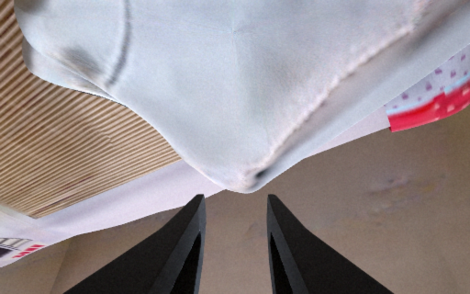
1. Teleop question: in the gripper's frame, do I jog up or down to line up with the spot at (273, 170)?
down
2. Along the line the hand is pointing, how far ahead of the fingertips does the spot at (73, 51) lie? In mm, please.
104 mm
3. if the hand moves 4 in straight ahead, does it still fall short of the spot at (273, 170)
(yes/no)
yes
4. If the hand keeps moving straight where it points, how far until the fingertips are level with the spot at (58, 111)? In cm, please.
25 cm
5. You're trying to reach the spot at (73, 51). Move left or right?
left
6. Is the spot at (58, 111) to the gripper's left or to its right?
left
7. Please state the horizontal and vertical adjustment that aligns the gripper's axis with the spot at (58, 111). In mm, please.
left 238 mm, down 64 mm
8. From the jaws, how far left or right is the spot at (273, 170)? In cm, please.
right 4 cm
